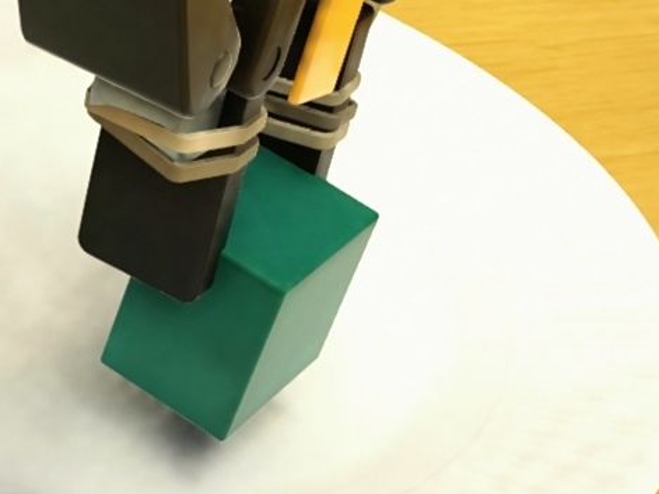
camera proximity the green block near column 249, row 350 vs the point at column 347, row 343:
green block near column 249, row 350
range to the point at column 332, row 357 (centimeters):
40.1
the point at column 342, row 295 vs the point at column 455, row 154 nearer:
point at column 342, row 295
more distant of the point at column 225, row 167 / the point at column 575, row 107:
point at column 575, row 107
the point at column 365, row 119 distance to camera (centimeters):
46.3
